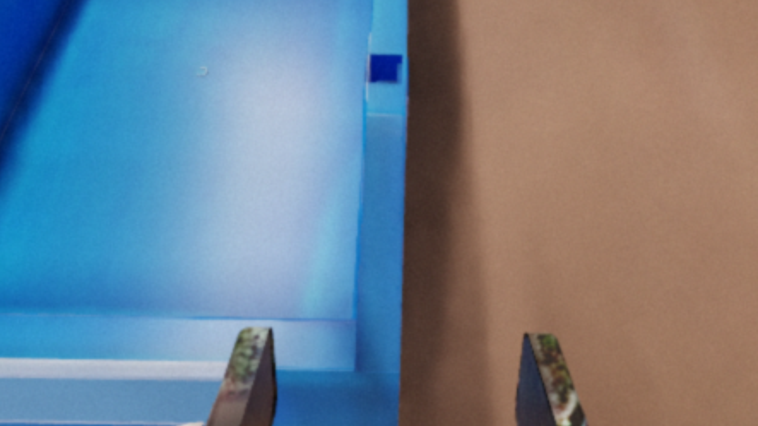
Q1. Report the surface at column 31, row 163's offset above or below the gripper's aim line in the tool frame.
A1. Down by 4.3 cm.

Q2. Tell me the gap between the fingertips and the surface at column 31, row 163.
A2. roughly 29.3 cm

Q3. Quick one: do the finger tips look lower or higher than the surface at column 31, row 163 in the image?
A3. Lower.

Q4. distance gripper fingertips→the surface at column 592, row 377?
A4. Roughly 18.8 cm.

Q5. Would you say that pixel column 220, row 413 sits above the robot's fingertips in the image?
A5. No.

